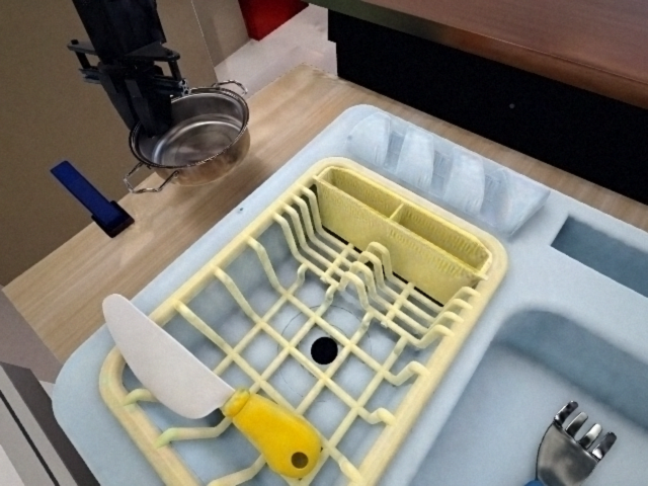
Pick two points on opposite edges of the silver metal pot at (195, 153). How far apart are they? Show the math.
True span: about 9.7 cm
Edges: (128, 146), (246, 127)
Span in pixels = sqrt((246 - 128)^2 + (146 - 127)^2) = 120 px
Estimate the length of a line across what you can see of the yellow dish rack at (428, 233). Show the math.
True span: about 15.2 cm
Edges: (268, 394), (460, 218)
Span in pixels = sqrt((460 - 268)^2 + (394 - 218)^2) = 260 px
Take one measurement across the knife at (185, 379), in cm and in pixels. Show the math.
True span: about 12.4 cm
Edges: (107, 326), (314, 467)
Span in pixels = sqrt((314 - 107)^2 + (467 - 326)^2) = 250 px
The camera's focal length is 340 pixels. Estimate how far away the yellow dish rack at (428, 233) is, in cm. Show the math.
Depth = focal length * true span / span in pixels = 340 * 15.2 / 260 = 19.9 cm
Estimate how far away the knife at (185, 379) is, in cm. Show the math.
Depth = focal length * true span / span in pixels = 340 * 12.4 / 250 = 16.9 cm
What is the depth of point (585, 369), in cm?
18.6
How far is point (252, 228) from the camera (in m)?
0.200
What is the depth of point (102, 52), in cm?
25.1
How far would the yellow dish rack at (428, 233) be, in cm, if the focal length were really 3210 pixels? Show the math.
Depth = focal length * true span / span in pixels = 3210 * 15.2 / 260 = 187.7 cm
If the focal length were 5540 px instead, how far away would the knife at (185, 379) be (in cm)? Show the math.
Depth = focal length * true span / span in pixels = 5540 * 12.4 / 250 = 274.8 cm
